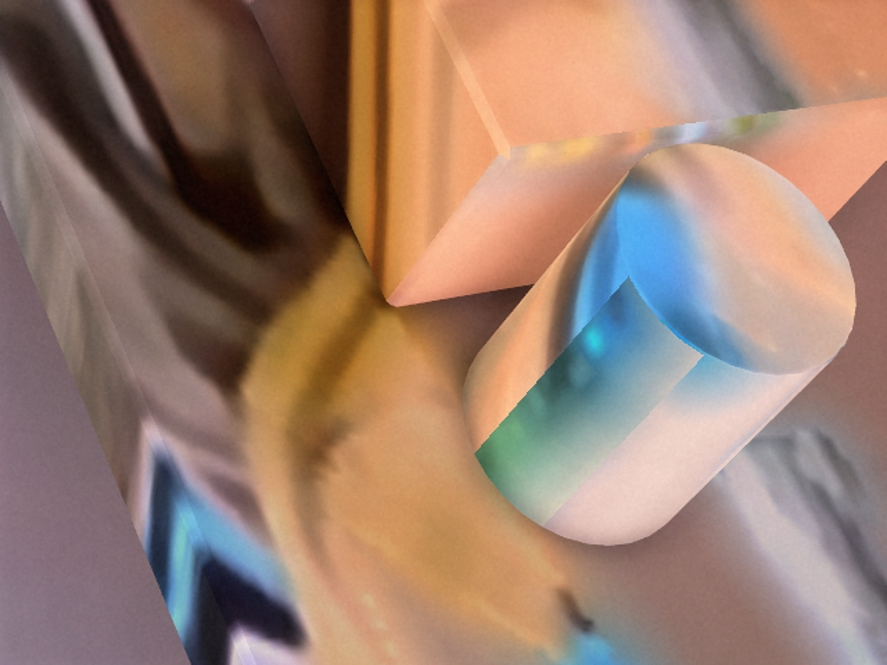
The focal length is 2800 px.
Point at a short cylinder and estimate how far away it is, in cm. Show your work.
Location: (607, 396)
Edges: (501, 494), (802, 194)
Apparent size = sqrt((802 - 501)^2 + (494 - 194)^2) = 425 px
True size ≈ 10.2 cm
Distance from the camera = focal length * true size / apparent size = 2800 * 10.2 / 425 = 67.2 cm
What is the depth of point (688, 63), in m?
0.688
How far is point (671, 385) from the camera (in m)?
0.631
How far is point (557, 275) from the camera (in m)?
0.654
